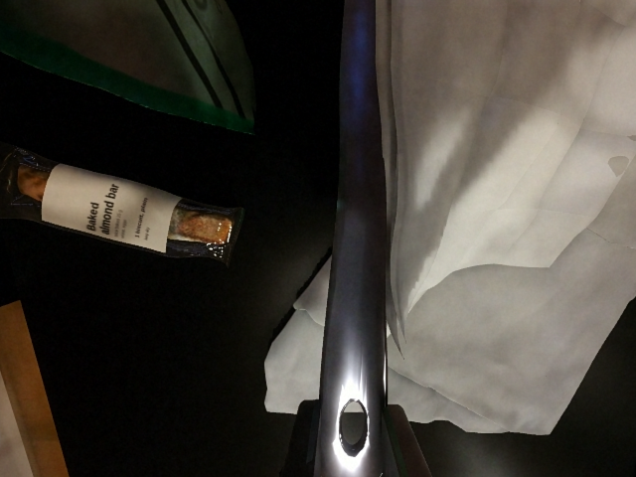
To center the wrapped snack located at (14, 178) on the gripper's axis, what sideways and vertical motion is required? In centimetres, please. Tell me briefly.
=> The gripper should go 19.3cm left and 9.9cm up.
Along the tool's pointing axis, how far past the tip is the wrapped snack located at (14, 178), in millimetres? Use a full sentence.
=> In the pointing direction, the distance still to close between the jaws and the wrapped snack located at (14, 178) is 64mm.
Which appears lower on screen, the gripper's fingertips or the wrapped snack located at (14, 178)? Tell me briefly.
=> The gripper's fingertips are lower in the picture.
